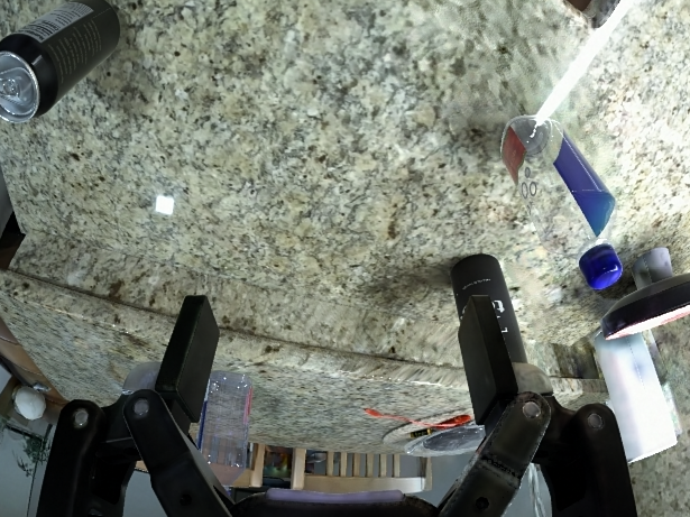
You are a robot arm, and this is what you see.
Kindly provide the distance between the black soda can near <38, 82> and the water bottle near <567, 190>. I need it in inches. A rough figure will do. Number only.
15

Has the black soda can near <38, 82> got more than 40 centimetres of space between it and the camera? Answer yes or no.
no

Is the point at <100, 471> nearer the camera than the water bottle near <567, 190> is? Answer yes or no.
yes

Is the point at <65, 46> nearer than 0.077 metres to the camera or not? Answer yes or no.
no

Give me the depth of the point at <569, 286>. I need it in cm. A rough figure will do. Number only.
55

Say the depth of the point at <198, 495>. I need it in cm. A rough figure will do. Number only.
6

